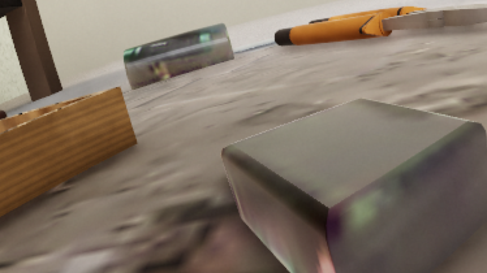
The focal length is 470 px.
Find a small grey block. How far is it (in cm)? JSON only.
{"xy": [384, 169], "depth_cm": 6.0}
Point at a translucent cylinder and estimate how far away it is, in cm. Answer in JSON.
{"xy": [201, 48], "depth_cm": 41.8}
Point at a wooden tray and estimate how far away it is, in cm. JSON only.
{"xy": [100, 128], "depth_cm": 17.2}
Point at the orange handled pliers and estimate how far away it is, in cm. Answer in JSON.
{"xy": [378, 18], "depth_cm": 31.4}
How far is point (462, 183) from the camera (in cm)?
6.7
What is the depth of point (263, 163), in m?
0.07
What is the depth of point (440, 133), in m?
0.07
